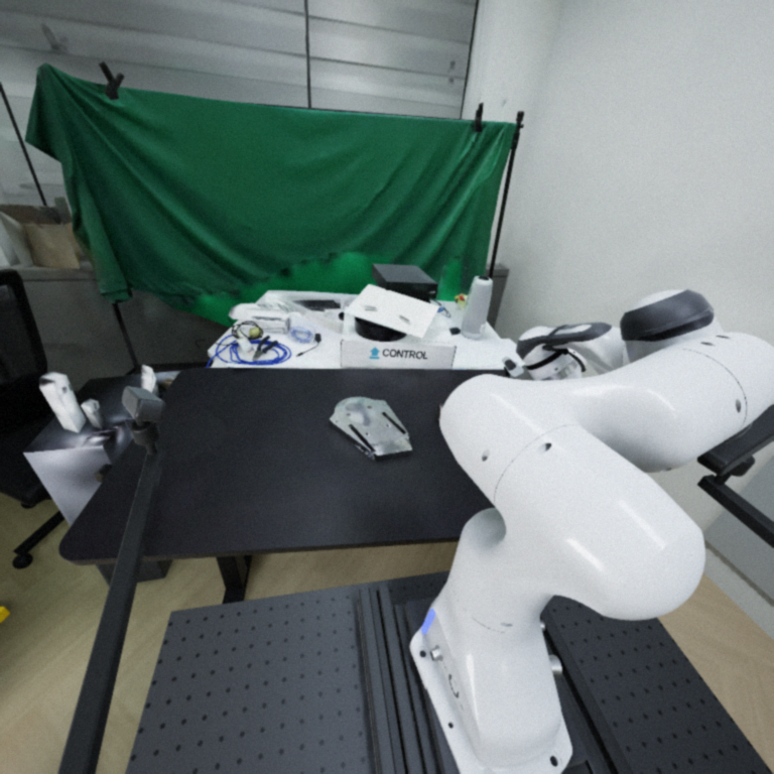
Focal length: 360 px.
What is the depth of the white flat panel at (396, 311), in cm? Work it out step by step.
True size ~ 29.4 cm
Opposite edges: (356, 298), (430, 322)
Apparent size = sqrt((430 - 356)**2 + (322 - 298)**2) = 78 px
Depth = focal length * true size / apparent size = 360 * 29.4 / 78 = 135.7 cm
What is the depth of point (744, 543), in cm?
139.3
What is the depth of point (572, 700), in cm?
50.1
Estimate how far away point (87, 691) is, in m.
0.342
